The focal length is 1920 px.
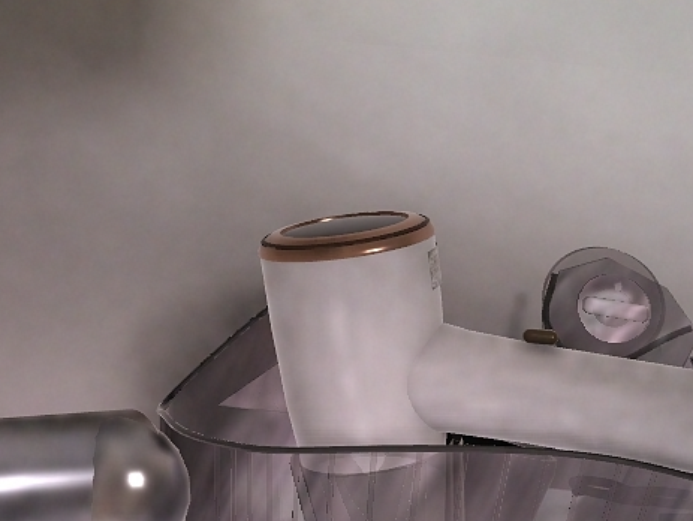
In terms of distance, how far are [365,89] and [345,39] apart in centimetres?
2.5

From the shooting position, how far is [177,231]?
905mm

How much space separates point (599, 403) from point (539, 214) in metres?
0.160

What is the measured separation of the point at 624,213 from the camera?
2.969 ft

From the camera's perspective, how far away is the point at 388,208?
90.4 centimetres

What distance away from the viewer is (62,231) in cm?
90.5

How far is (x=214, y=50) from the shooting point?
0.896 m

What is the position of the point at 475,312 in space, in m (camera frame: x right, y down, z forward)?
(0.061, 0.024, 0.910)

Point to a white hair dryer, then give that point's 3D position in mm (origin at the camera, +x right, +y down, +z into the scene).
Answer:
(353, 388), at (3, 51, 768)

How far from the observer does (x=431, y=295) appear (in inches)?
30.65

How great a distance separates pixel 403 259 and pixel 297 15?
17.8 cm

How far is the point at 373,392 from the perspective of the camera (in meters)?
0.769

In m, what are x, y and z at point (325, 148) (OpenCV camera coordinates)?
(-0.010, -0.052, 0.901)

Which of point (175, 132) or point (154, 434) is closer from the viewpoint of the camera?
point (154, 434)

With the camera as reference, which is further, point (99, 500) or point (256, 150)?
point (256, 150)

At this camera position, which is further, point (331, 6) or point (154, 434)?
point (331, 6)

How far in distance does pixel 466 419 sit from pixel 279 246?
0.338 ft

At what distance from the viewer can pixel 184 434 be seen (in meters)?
0.825
